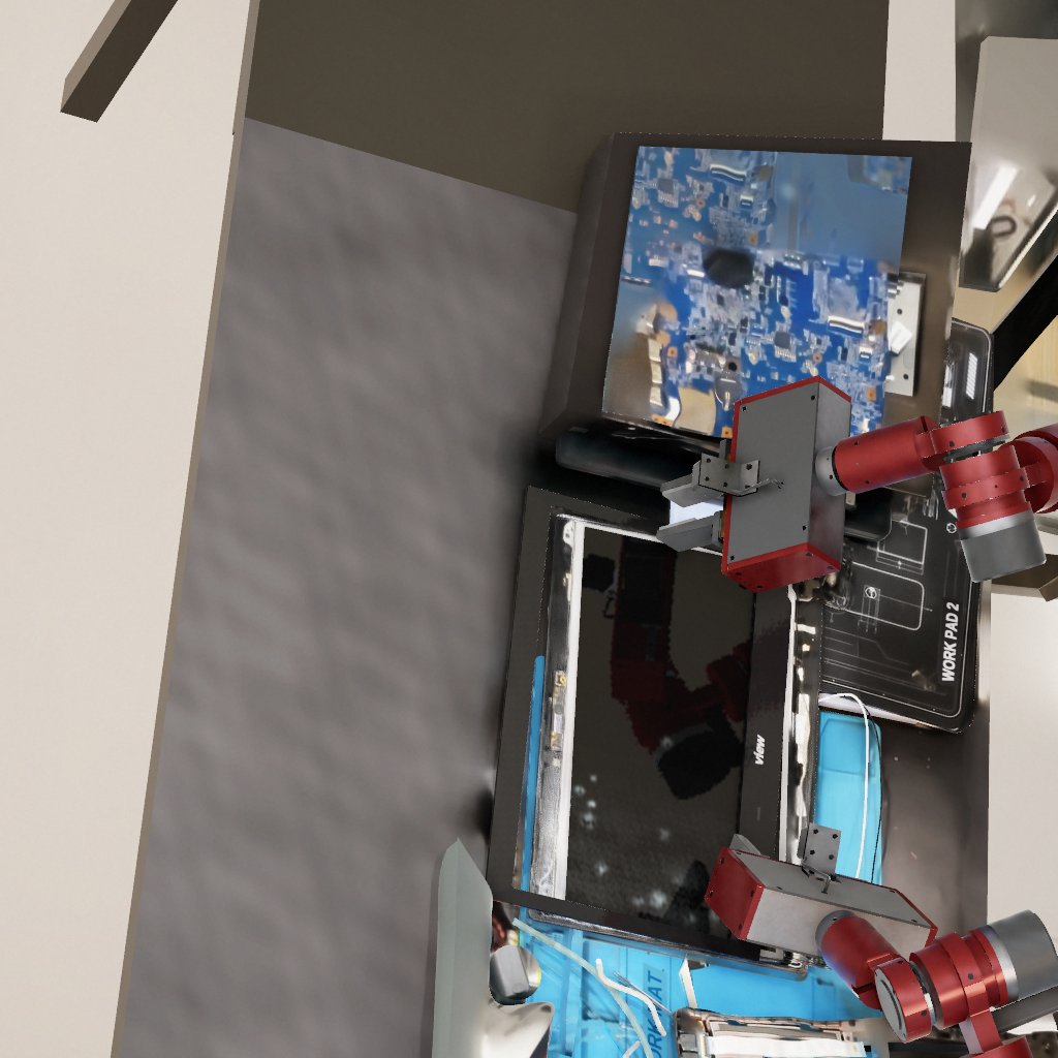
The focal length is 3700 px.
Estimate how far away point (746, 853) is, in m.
2.745
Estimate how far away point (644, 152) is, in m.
3.005
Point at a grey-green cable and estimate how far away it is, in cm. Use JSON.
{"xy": [617, 996], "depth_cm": 276.7}
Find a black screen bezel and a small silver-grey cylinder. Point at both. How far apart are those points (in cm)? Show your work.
Black screen bezel: at (516, 702), depth ≈ 283.2 cm
Small silver-grey cylinder: at (505, 974), depth ≈ 273.7 cm
Difference in the image plane ≈ 19.8 cm
Depth difference = 283.2 - 273.7 = 9.5 cm
Total distance = √(difference in the image plane² + depth difference²) = √(19.8² + 9.5²) = 22.0 cm
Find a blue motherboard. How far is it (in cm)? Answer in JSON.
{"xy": [810, 234], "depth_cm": 303.9}
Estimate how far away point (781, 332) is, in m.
2.985
